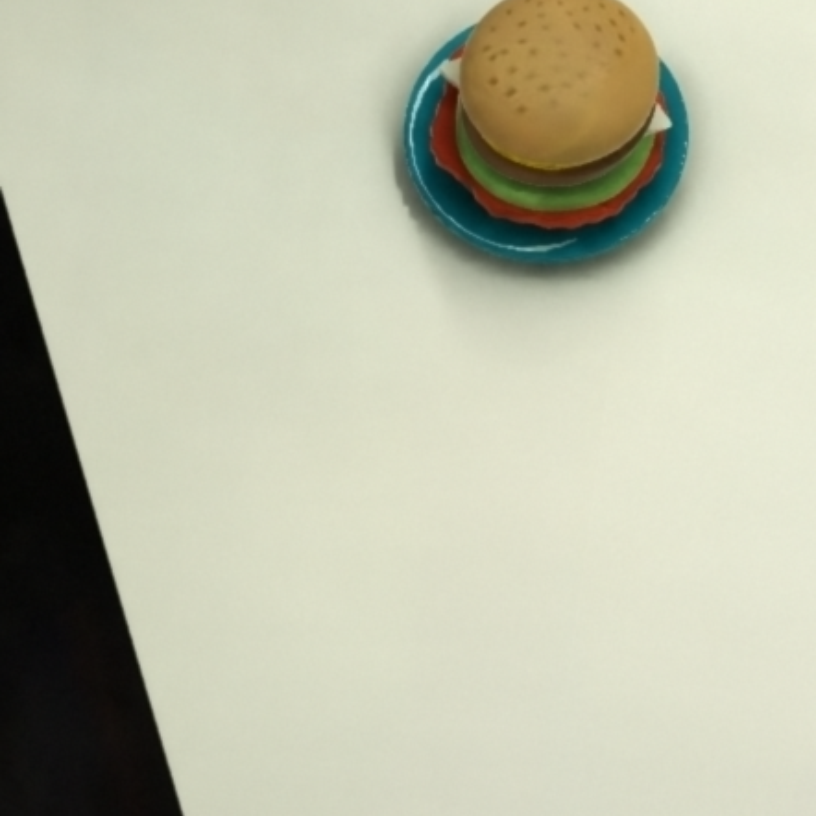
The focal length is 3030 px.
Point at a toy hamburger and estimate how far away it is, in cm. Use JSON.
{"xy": [588, 60], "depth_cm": 98.4}
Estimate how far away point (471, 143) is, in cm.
100.3
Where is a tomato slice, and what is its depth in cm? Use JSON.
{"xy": [449, 146], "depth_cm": 101.9}
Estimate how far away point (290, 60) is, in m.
1.065
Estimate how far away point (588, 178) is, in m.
0.998
